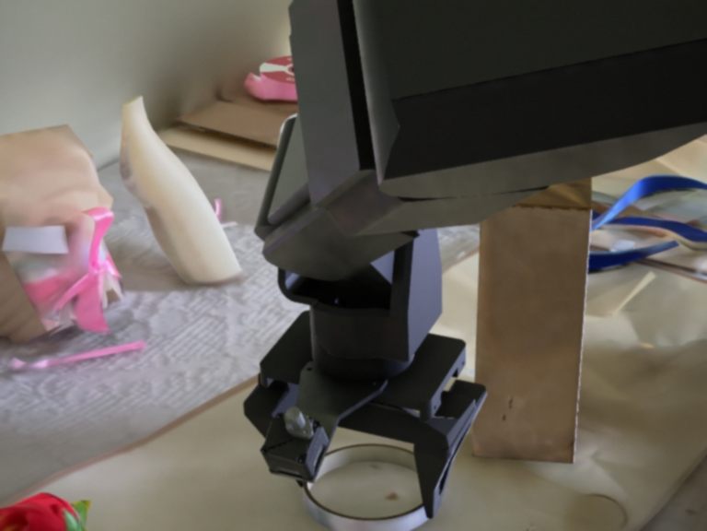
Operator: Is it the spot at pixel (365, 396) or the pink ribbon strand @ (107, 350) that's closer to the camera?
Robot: the spot at pixel (365, 396)
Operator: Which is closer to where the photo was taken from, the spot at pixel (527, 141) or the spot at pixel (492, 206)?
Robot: the spot at pixel (527, 141)
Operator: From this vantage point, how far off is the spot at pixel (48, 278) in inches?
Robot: approx. 41.5 in
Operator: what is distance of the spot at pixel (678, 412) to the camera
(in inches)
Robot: approx. 38.8 in
